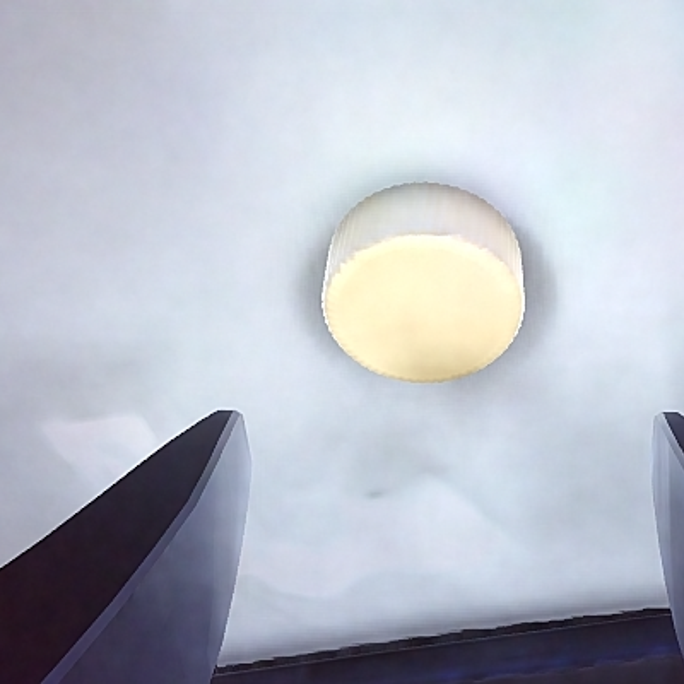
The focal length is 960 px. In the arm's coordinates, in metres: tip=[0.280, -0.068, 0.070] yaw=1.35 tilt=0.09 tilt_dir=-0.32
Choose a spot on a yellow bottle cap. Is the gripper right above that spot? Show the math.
Yellow bottle cap: pixel (389, 281)
Where the gripper would land: (452, 273)
Gap right in the image ≈ -0.009 m
Gap up in the image ≈ -0.001 m
Image right, in the arm's axes = (cos(yaw), sin(yaw)) = (cos(1.35), sin(1.35)) = (0.219, 0.976)
Image up, in the arm's axes = (-sin(yaw), cos(yaw)) = (-0.976, 0.219)
Move = gap right × image right + gap up × image up = -0.009 × (0.219, 0.976) + (-0.001) × (-0.976, 0.219) = (-0.001, -0.009) m
New position = tip + move = (0.280, -0.068) + (-0.001, -0.009) = (0.279, -0.077) m
Length of the move = √((-0.001)² + (-0.009)²) = 0.009 m
Lined up (within 0.02 m)? 0.009 < 0.02, so yes
